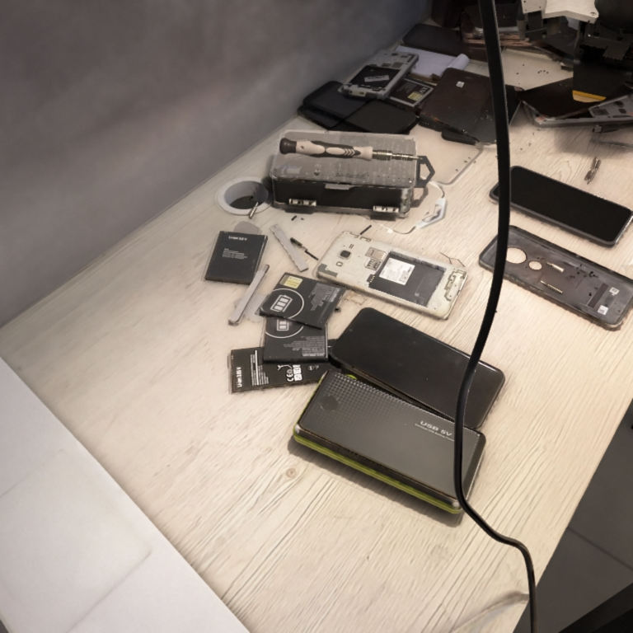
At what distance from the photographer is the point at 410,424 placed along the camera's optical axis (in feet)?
1.567

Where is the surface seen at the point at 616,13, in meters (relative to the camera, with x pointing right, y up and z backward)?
(0.293, 0.295, -0.561)

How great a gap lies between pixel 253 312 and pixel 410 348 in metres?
0.162

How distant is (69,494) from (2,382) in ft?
0.461

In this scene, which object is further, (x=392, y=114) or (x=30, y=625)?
(x=392, y=114)

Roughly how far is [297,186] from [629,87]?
1.689ft

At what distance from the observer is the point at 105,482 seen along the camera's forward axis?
1.523ft

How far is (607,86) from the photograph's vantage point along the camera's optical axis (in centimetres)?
61.3

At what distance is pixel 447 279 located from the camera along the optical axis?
1.964ft

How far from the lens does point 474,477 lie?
0.457 metres

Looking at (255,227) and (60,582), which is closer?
(60,582)

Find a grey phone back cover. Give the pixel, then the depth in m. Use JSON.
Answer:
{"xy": [617, 302], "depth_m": 0.582}

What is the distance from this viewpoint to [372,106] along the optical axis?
0.792 meters

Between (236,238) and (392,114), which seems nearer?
(236,238)

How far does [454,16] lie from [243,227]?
56.6cm

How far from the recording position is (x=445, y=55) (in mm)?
893

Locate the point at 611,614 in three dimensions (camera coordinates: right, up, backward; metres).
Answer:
(0.325, -0.329, -0.635)

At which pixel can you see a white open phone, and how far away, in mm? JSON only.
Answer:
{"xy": [357, 270], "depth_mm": 610}

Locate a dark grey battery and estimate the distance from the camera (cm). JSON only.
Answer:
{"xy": [301, 300], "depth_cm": 58.8}

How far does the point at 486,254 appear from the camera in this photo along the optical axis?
628 mm
